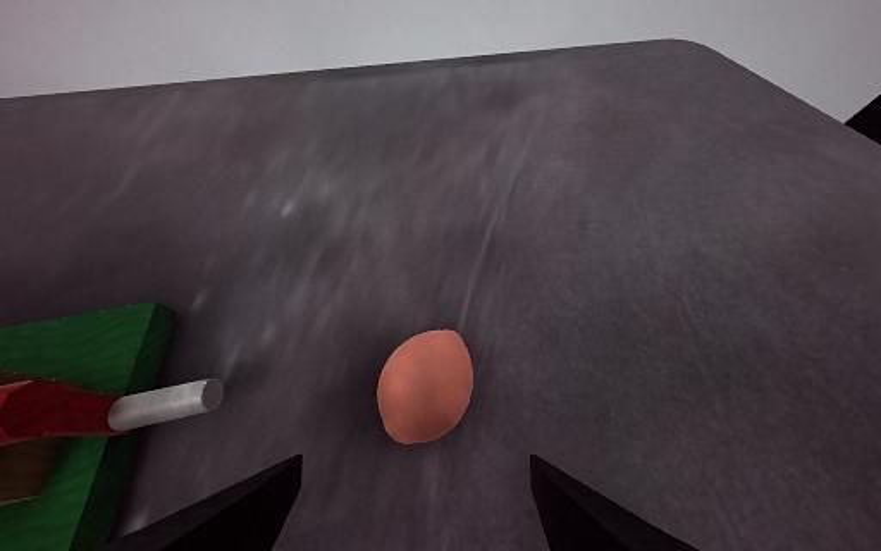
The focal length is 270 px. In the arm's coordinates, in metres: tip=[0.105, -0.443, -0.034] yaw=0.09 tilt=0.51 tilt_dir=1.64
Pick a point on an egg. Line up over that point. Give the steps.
Egg: pixel (427, 367)
Where the gripper would land: (423, 465)
Gap right in the image ≈ 0.002 m
Gap up in the image ≈ 0.036 m
Image right, in the arm's axes = (cos(yaw), sin(yaw)) = (cos(0.09), sin(0.09)) = (0.996, 0.090)
Image up, in the arm's axes = (-sin(yaw), cos(yaw)) = (-0.090, 0.996)
Move = gap right × image right + gap up × image up = 0.002 × (0.996, 0.090) + 0.036 × (-0.090, 0.996) = (-0.001, 0.036) m
Target = tip + move = (0.105, -0.443) + (-0.001, 0.036) = (0.104, -0.407) m
Length of the move = √((-0.001)² + 0.036²) = 0.036 m
Lined up before moving (within 0.02 m)? 0.036 ≥ 0.02, so no
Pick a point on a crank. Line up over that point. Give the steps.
Crank: pixel (67, 408)
Where the gripper would land: (423, 465)
Gap right in the image ≈ -0.130 m
Gap up in the image ≈ 0.020 m
Image right, in the arm's axes = (cos(yaw), sin(yaw)) = (cos(0.09), sin(0.09)) = (0.996, 0.090)
Image up, in the arm's axes = (-sin(yaw), cos(yaw)) = (-0.090, 0.996)
Move = gap right × image right + gap up × image up = -0.130 × (0.996, 0.090) + 0.020 × (-0.090, 0.996) = (-0.131, 0.008) m
Target = tip + move = (0.105, -0.443) + (-0.131, 0.008) = (-0.026, -0.435) m
Length of the move = √((-0.131)² + 0.008²) = 0.131 m
Lined up before moving (within 0.02 m)? 0.131 ≥ 0.02, so no
